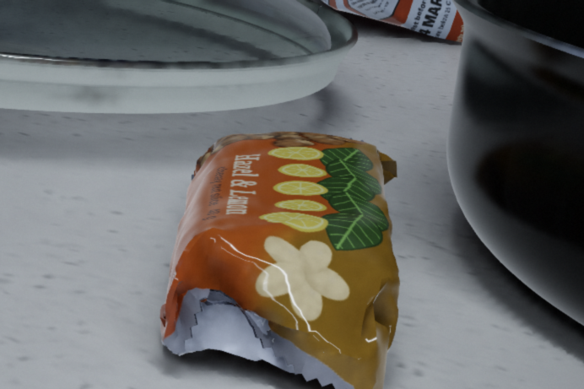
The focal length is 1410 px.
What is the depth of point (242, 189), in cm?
28.1
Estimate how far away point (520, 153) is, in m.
0.29
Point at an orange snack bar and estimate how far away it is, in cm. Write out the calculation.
Position in the image: (328, 299)
Edge pixels: (177, 234), (399, 279)
Size in the image = √((399 − 177)² + (279 − 234)²) = 227 px
Actual size ≈ 4.1 cm
Depth = focal length × actual size ÷ size in the image = 1410 × 4.1 ÷ 227 = 25.5 cm
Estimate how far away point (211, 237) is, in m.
0.24
